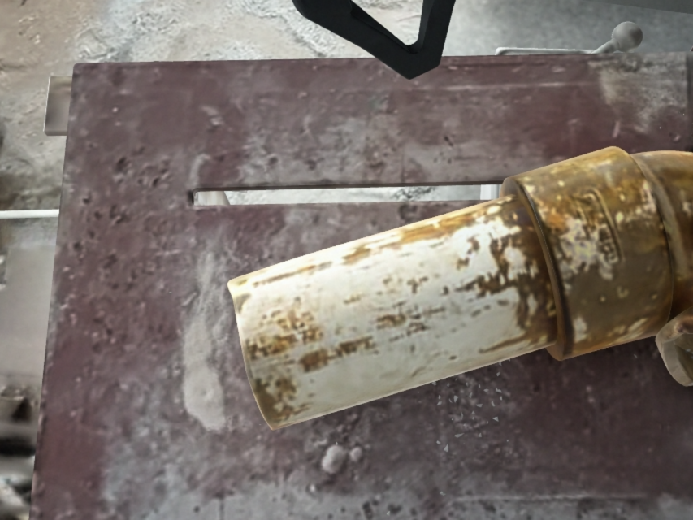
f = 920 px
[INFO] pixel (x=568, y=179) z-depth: 16.5 in.
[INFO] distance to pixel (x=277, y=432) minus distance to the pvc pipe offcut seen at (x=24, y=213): -30.9 in.
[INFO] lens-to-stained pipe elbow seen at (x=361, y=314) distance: 16.0 in.
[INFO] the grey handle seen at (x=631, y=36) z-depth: 26.8 in.
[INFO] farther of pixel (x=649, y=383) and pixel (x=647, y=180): Pixel (x=649, y=383).
